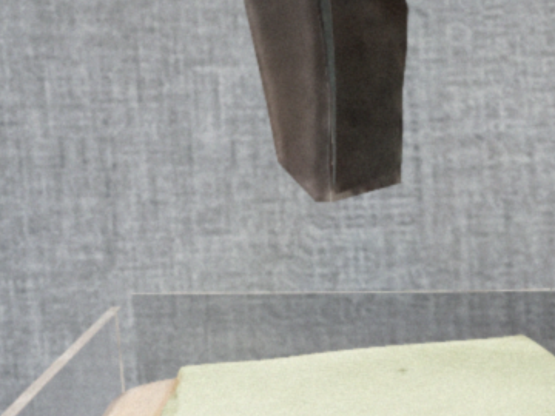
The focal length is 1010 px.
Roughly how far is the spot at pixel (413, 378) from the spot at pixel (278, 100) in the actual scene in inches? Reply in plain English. The vector from the spot at pixel (413, 378) to the spot at pixel (278, 100) has a length of 3.6 in.
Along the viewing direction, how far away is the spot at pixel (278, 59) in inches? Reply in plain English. The spot at pixel (278, 59) has a depth from the camera of 6.6 in.
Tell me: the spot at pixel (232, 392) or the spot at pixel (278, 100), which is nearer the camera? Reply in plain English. Looking at the spot at pixel (232, 392) and the spot at pixel (278, 100), what sits nearer the lens is the spot at pixel (278, 100).
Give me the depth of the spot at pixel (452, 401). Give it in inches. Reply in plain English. Relative to the camera, the spot at pixel (452, 401) sits at a depth of 8.5 in.
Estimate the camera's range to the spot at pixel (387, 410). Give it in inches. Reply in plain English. The spot at pixel (387, 410) lies at roughly 8.5 in from the camera.
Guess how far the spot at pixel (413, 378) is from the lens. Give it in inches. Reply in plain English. The camera is separated from the spot at pixel (413, 378) by 9.2 in.
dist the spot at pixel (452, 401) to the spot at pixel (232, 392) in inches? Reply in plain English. Measured point to point, the spot at pixel (452, 401) and the spot at pixel (232, 392) are 2.1 in apart.
